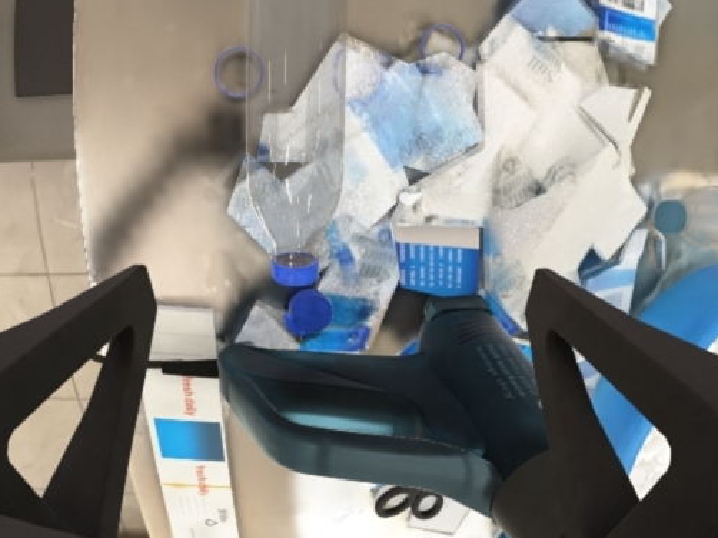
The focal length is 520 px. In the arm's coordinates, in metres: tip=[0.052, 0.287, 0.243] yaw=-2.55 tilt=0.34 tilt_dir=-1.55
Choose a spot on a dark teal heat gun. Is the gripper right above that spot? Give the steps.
Dark teal heat gun: at (462, 384)
Spot straight below the gripper: (286, 161)
Offset right in the picture ~ 0.093 m
Offset up in the picture ~ -0.124 m
Picture right, in the arm's axes = (cos(yaw), sin(yaw)) = (cos(-2.55), sin(-2.55)) = (-0.830, -0.558)
Picture up, in the arm's axes = (-sin(yaw), cos(yaw)) = (0.558, -0.830)
Move = offset right * picture right + offset up * picture up = 0.093 * (-0.830, -0.558) + (-0.124) * (0.558, -0.830) = (-0.146, 0.051) m
Target = tip + move = (0.052, 0.287) + (-0.146, 0.051) = (-0.094, 0.338) m
Distance to move = sqrt((-0.146)**2 + 0.051**2) = 0.155 m
Lined up (within 0.02 m)? 0.155 >= 0.02, so no
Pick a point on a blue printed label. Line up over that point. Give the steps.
Blue printed label: at (628, 0)
Spot straight below the gripper: (286, 161)
Offset right in the picture ~ 0.257 m
Offset up in the picture ~ 0.113 m
Picture right, in the arm's axes = (cos(yaw), sin(yaw)) = (cos(-2.55), sin(-2.55)) = (-0.830, -0.558)
Picture up, in the arm's axes = (-sin(yaw), cos(yaw)) = (0.558, -0.830)
Move = offset right * picture right + offset up * picture up = 0.257 * (-0.830, -0.558) + 0.113 * (0.558, -0.830) = (-0.150, -0.237) m
Target = tip + move = (0.052, 0.287) + (-0.150, -0.237) = (-0.098, 0.050) m
Distance to move = sqrt((-0.150)**2 + (-0.237)**2) = 0.280 m
Already lined up (within 0.02 m)? 0.280 >= 0.02, so no
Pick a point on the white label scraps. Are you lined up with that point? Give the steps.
White label scraps: at (515, 185)
Spot straight below the gripper: (286, 161)
Offset right in the picture ~ 0.160 m
Offset up in the picture ~ -0.028 m
Picture right, in the arm's axes = (cos(yaw), sin(yaw)) = (cos(-2.55), sin(-2.55)) = (-0.830, -0.558)
Picture up, in the arm's axes = (-sin(yaw), cos(yaw)) = (0.558, -0.830)
Move = offset right * picture right + offset up * picture up = 0.160 * (-0.830, -0.558) + (-0.028) * (0.558, -0.830) = (-0.148, -0.066) m
Target = tip + move = (0.052, 0.287) + (-0.148, -0.066) = (-0.096, 0.221) m
Distance to move = sqrt((-0.148)**2 + (-0.066)**2) = 0.162 m
Lined up (within 0.02 m)? 0.162 >= 0.02, so no
